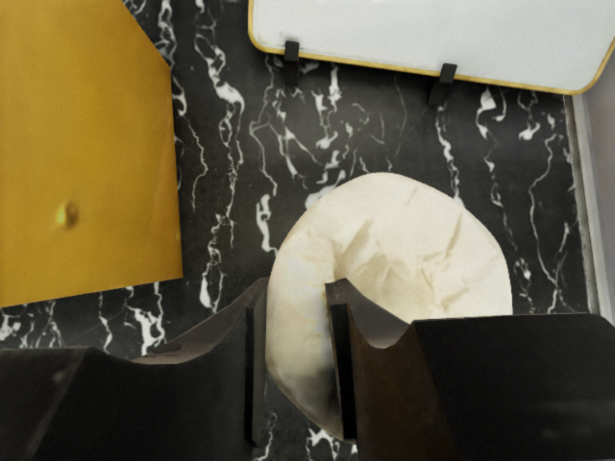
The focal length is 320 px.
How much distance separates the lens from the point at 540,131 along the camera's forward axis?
11.74 inches

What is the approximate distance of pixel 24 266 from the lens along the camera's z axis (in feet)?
0.416

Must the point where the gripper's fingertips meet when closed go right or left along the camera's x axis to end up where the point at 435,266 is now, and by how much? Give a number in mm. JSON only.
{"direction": "right", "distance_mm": 61}

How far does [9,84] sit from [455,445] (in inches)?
7.24

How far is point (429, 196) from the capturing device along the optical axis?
14.6 cm

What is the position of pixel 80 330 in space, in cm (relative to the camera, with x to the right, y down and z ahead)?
(-20.3, 9.0, 28.3)

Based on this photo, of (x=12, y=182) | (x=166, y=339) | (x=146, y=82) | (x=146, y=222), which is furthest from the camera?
(x=166, y=339)

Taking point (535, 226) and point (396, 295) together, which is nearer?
point (396, 295)

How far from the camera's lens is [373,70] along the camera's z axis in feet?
0.993

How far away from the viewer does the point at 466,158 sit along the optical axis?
0.296 m

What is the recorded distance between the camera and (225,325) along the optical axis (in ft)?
0.298

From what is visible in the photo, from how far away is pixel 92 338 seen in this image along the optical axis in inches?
11.12

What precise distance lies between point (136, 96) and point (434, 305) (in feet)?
0.794

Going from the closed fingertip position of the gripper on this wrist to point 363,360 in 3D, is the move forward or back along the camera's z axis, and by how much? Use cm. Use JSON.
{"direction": "back", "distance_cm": 6.7}

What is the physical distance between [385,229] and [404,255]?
1.4 cm

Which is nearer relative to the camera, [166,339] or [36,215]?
[36,215]

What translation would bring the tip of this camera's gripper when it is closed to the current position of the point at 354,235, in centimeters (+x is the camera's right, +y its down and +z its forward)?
(2.4, -1.6, -0.5)

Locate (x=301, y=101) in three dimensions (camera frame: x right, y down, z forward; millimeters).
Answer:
(-6, -123, 300)

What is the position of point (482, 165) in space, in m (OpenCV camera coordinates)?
(0.164, -0.061, 0.295)

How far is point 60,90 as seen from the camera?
0.156m

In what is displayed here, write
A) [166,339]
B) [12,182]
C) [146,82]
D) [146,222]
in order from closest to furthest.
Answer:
1. [12,182]
2. [146,222]
3. [146,82]
4. [166,339]

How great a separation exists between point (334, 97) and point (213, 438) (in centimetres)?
29.1

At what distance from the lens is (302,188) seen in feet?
0.963

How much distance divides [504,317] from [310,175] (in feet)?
0.881

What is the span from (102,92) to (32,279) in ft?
0.394

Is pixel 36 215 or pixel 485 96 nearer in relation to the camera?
pixel 36 215

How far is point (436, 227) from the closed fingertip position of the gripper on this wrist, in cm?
6.5
